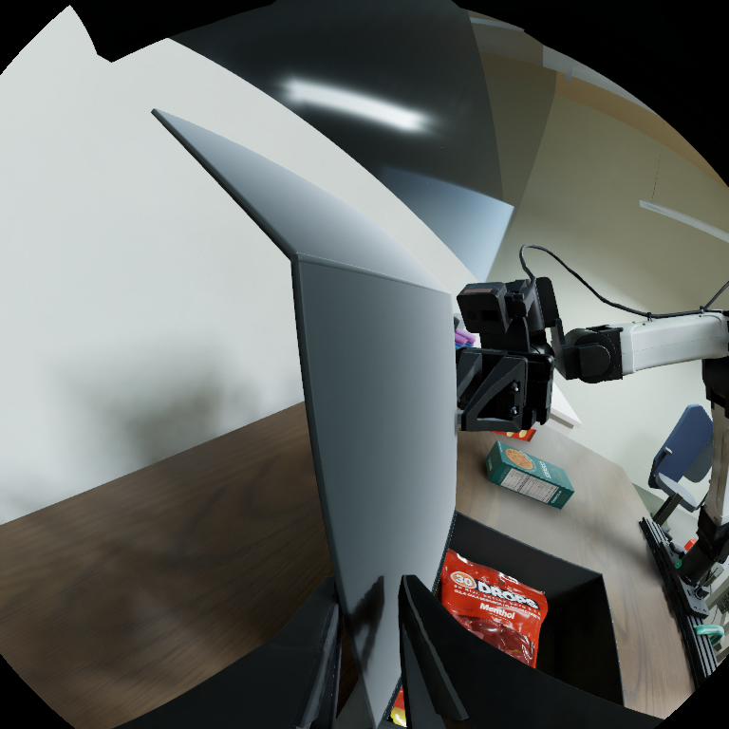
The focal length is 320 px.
Q: From this vantage point, how far off is pixel [142, 168], in cm?
A: 18.7 centimeters
Q: Can you tell me whether the teal cookie box at [513, 475] or pixel [41, 457] is closer to the camera?
A: Pixel [41, 457]
Q: Pixel [154, 315] and pixel [243, 160]: which one is nearer to the camera?
A: Pixel [243, 160]
Q: Q: distance between pixel [142, 168] and the teal cookie box at [513, 475], in cm?
A: 60.8 centimeters
Q: From the camera, how far is pixel [387, 558], in cm?
A: 8.4 centimeters
Q: Along the viewing direction, how far away is pixel [641, 573], in cm?
A: 30.9 centimeters
